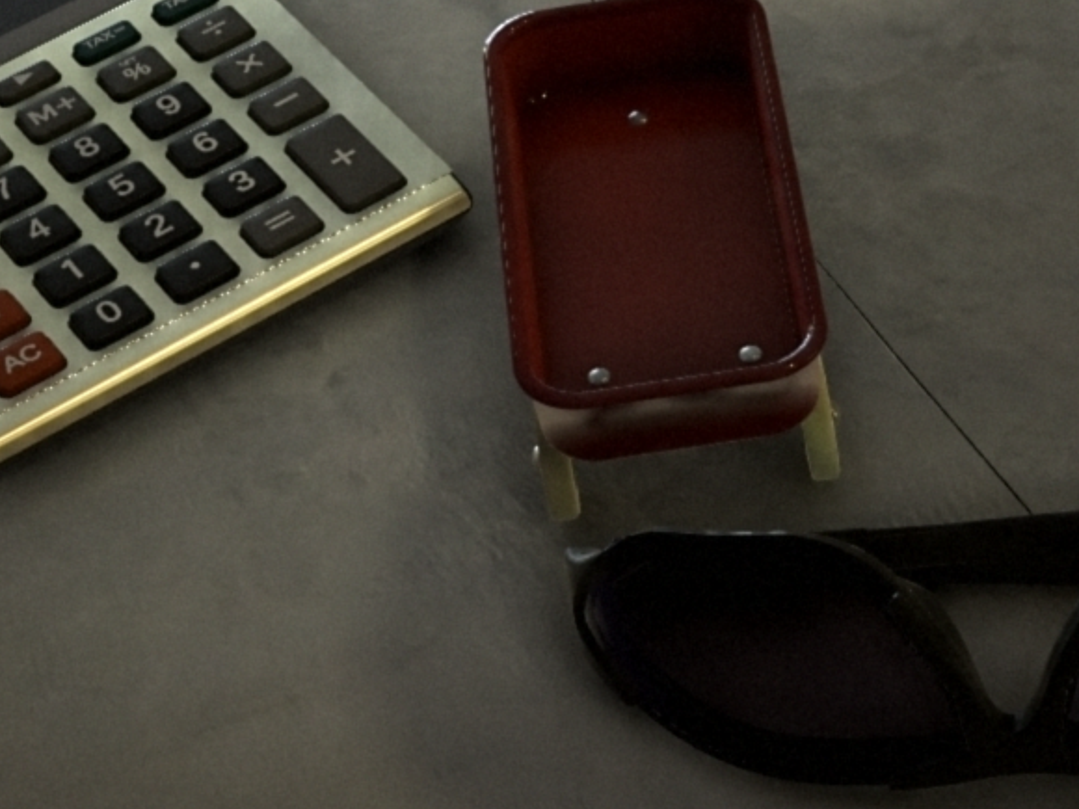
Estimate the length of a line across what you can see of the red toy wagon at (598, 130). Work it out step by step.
Actual span ≈ 5.0 cm
Edges: (491, 148), (782, 102)
Apparent span = sqrt((782 - 491)^2 + (148 - 102)^2) = 295 px
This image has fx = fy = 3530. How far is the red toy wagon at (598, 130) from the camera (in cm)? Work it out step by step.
Distance = focal length * actual span / apparent span = 3530 * 5.0 / 295 = 59.8 cm
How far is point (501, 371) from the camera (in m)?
0.617
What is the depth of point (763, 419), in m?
0.555
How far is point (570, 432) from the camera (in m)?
0.555
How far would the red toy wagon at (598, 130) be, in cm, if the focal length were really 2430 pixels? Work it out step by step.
Distance = focal length * actual span / apparent span = 2430 * 5.0 / 295 = 41.2 cm
